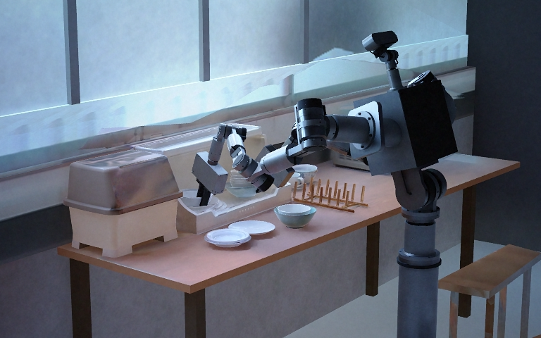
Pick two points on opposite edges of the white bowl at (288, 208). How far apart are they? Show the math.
Actual size ≈ 11.7 cm
Edges: (277, 209), (310, 209)
Size in the image = 310 − 277 = 33 px
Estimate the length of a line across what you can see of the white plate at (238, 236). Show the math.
Actual size ≈ 14.6 cm
Edges: (205, 235), (249, 235)
Size in the image = 249 − 205 = 44 px
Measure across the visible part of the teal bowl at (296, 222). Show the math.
Actual size ≈ 11.9 cm
Edges: (278, 217), (312, 217)
Size in the image = 312 − 278 = 34 px
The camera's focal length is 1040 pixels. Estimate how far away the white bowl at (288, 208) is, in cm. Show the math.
Distance from the camera = focal length × actual size ÷ size in the image = 1040 × 11.7 ÷ 33 = 368.7 cm
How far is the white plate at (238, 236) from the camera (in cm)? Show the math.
Distance from the camera = focal length × actual size ÷ size in the image = 1040 × 14.6 ÷ 44 = 345.1 cm
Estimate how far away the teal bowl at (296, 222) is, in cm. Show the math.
Distance from the camera = focal length × actual size ÷ size in the image = 1040 × 11.9 ÷ 34 = 364.0 cm
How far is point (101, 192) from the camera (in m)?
3.275
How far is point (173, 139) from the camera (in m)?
3.804
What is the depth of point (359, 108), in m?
3.192
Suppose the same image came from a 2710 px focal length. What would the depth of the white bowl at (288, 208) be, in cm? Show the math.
Distance from the camera = focal length × actual size ÷ size in the image = 2710 × 11.7 ÷ 33 = 960.8 cm
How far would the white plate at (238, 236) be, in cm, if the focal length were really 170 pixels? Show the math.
Distance from the camera = focal length × actual size ÷ size in the image = 170 × 14.6 ÷ 44 = 56.4 cm
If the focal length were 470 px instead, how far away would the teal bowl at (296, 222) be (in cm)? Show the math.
Distance from the camera = focal length × actual size ÷ size in the image = 470 × 11.9 ÷ 34 = 164.5 cm
